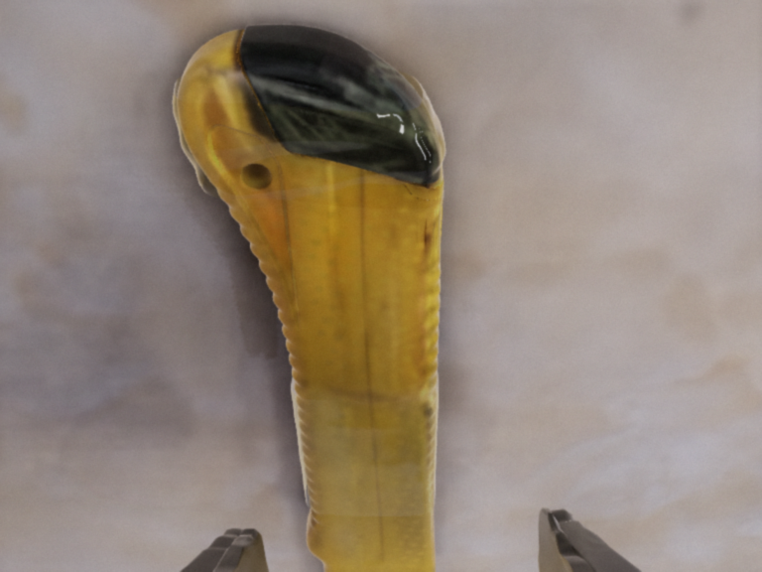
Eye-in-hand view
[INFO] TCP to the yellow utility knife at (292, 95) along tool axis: 12 millimetres
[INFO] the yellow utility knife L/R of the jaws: Left
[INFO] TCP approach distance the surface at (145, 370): 22 millimetres
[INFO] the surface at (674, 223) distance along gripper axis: 25 millimetres
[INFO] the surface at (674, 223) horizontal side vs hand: Right
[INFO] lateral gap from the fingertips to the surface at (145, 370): Left 42 millimetres
